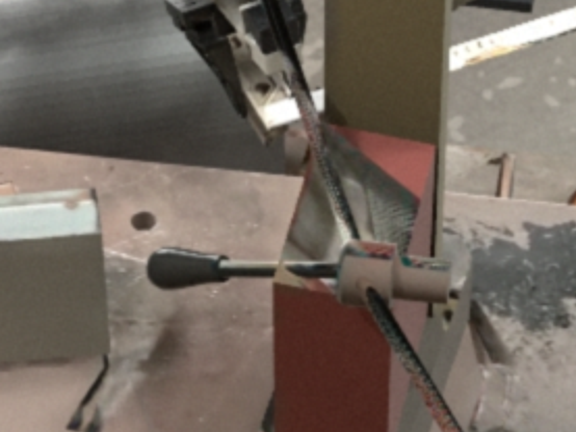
Ranking the point at <439, 131> and the point at <260, 152> by distance from the camera, which comes out farther?
The point at <260, 152> is the farther one.
the depth at the try square at <510, 36>?
2.37 metres from the camera.
Find the distance between the point at <34, 202> and the camera.
2.15 metres or so.
